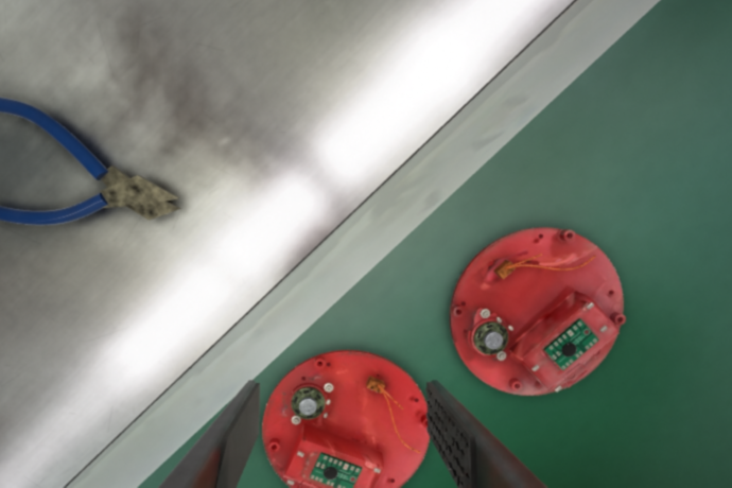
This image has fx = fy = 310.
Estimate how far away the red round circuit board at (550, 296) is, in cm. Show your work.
Real size ≈ 12.7 cm
Edge pixels: (474, 373), (599, 248)
Size in the image = √((599 - 474)² + (373 - 248)²) = 177 px
Depth = focal length · real size / size in the image = 310 · 12.7 / 177 = 22.2 cm
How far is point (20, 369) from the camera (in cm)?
22.9
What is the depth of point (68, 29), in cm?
20.2
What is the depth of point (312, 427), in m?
0.23
